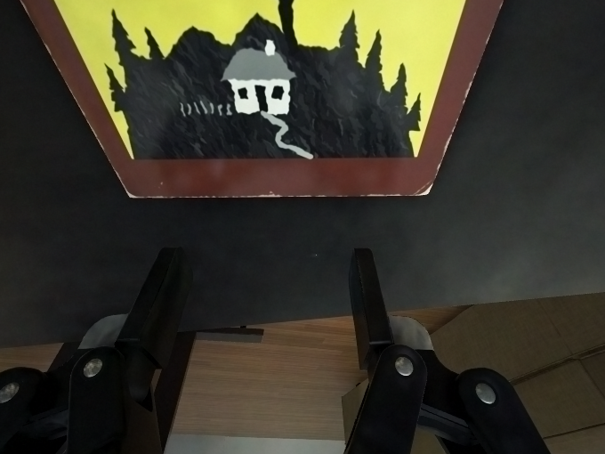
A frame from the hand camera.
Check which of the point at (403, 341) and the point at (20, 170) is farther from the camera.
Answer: the point at (20, 170)
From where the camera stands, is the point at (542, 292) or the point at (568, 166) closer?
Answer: the point at (568, 166)
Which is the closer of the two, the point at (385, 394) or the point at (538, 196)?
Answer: the point at (385, 394)
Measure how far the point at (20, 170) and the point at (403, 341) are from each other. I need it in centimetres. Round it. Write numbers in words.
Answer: fifteen centimetres
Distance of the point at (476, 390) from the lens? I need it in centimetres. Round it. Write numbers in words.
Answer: seven centimetres
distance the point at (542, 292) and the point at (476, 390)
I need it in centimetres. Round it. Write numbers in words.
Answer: fifteen centimetres
